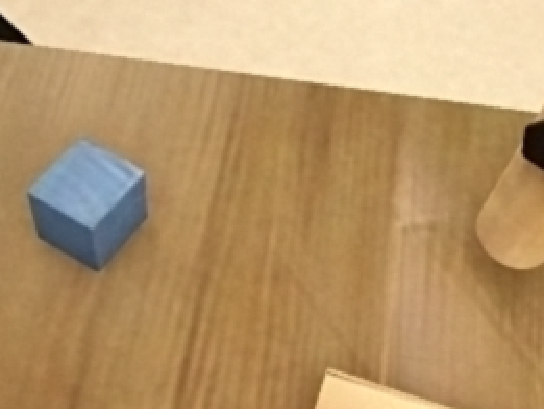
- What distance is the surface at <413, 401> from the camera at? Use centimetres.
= 30.0
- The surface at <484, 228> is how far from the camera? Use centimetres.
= 33.2
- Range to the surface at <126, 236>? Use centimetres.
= 35.0
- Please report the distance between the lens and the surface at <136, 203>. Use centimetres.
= 34.3
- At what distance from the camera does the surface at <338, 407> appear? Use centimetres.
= 30.9
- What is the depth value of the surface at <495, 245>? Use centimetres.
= 32.9
